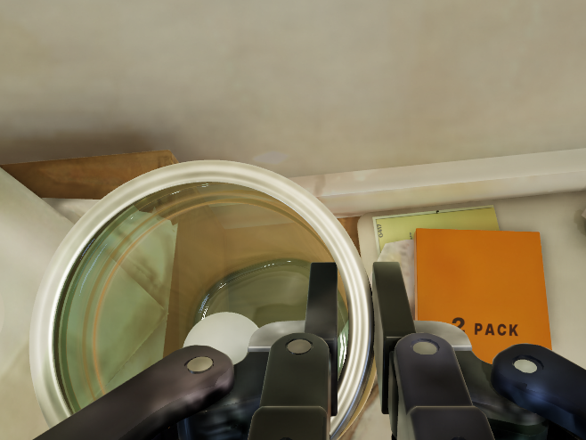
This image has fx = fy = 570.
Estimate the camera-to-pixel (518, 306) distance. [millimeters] Around 408 millimetres.
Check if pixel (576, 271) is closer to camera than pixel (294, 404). no
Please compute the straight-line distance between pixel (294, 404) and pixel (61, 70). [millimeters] They're about 253 millimetres apart.
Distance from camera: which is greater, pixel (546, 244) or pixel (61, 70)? Pixel (546, 244) is the more distant one.
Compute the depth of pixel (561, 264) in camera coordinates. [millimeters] Around 433 millimetres.
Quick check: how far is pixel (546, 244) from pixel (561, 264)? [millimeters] They're about 19 millimetres apart.
